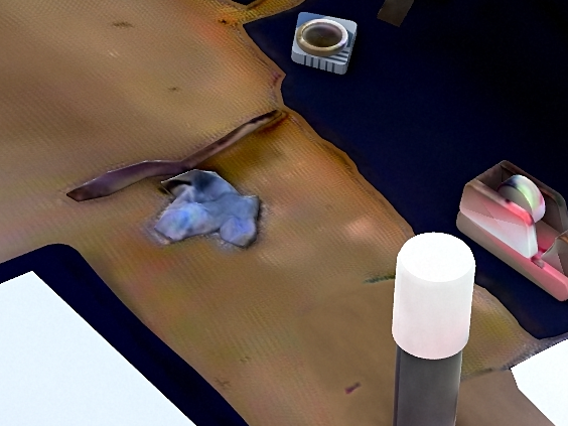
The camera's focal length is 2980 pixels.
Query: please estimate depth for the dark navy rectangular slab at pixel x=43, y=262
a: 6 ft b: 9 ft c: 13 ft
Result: b: 9 ft
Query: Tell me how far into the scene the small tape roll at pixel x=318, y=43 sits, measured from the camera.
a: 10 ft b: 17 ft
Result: a: 10 ft
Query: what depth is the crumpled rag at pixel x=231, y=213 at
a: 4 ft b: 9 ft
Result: b: 9 ft
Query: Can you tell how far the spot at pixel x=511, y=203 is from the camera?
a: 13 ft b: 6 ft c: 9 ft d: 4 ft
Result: c: 9 ft
